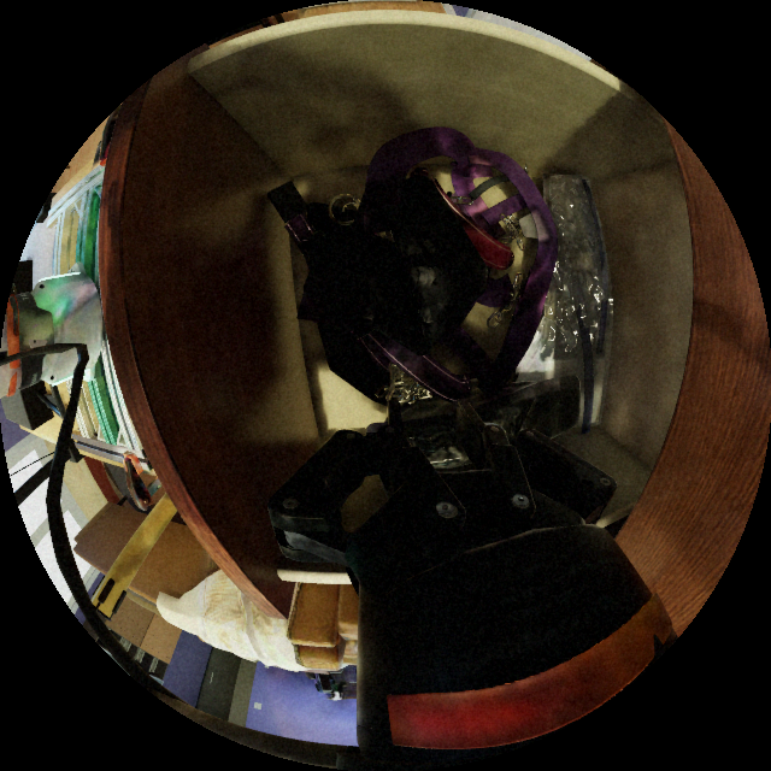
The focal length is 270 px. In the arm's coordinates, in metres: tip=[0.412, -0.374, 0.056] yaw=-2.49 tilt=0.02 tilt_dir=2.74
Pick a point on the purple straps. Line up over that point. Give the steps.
Purple straps: at (435, 376)
Spot straight below the gripper: (414, 383)
Offset right in the picture ≈ 0.013 m
Offset up in the picture ≈ 0.012 m
Picture right, in the arm's axes = (cos(yaw), sin(yaw)) = (cos(-2.49), sin(-2.49)) = (-0.795, -0.606)
Picture up, in the arm's axes = (-sin(yaw), cos(yaw)) = (0.606, -0.795)
Move = offset right × picture right + offset up × picture up = 0.013 × (-0.795, -0.606) + 0.012 × (0.606, -0.795) = (-0.003, -0.017) m
Target = tip + move = (0.412, -0.374) + (-0.003, -0.017) = (0.409, -0.391) m
Length of the move = √((-0.003)² + (-0.017)²) = 0.017 m
Lined up before moving (within 0.02 m)? 0.017 < 0.02, so yes
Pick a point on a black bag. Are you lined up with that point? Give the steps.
Black bag: at (427, 218)
Spot straight below the gripper: (414, 383)
Offset right in the picture ≈ -0.003 m
Offset up in the picture ≈ 0.128 m
Picture right, in the arm's axes = (cos(yaw), sin(yaw)) = (cos(-2.49), sin(-2.49)) = (-0.795, -0.606)
Picture up, in the arm's axes = (-sin(yaw), cos(yaw)) = (0.606, -0.795)
Move = offset right × picture right + offset up × picture up = -0.003 × (-0.795, -0.606) + 0.128 × (0.606, -0.795) = (0.080, -0.100) m
Target = tip + move = (0.412, -0.374) + (0.080, -0.100) = (0.492, -0.474) m
Length of the move = √(0.080² + (-0.100)²) = 0.128 m
Lined up (within 0.02 m)? 0.128 ≥ 0.02, so no
